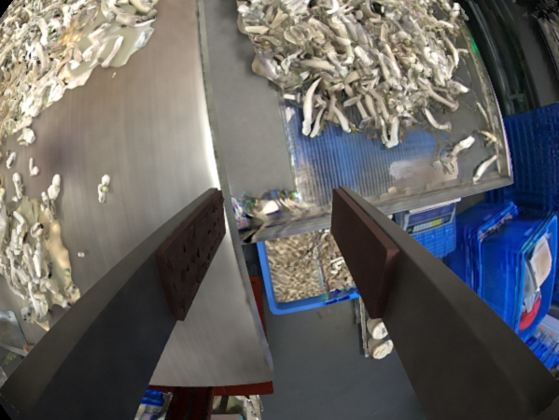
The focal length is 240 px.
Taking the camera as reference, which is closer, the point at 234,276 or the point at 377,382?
the point at 234,276

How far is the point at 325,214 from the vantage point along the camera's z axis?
402 mm

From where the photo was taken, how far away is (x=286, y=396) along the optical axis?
3.562 feet

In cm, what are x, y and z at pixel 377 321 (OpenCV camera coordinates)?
(46.6, 53.3, 97.8)

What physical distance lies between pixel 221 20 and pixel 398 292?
20.44 inches

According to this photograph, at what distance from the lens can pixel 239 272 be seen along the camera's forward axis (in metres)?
0.23

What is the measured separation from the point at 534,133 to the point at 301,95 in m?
1.41

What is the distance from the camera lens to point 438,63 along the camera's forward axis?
335 millimetres

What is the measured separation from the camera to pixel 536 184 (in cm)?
76.4

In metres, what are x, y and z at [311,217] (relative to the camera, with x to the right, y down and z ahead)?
(0.054, 0.012, 0.402)

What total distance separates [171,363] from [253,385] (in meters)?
0.73

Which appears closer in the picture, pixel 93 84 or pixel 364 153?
pixel 93 84

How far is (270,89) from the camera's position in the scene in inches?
15.04

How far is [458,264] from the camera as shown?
0.97 m

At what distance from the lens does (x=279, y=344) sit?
103.5 centimetres

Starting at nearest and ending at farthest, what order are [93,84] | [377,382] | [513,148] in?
[93,84], [513,148], [377,382]

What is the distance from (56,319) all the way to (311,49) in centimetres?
59.1

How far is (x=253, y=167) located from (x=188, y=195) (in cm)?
19.8

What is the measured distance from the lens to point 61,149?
0.20 m

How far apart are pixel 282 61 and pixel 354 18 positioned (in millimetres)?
131

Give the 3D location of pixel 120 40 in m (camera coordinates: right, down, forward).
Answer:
(-0.185, -0.196, 0.181)

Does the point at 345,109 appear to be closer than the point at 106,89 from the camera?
No

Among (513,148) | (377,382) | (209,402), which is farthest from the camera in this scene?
(377,382)
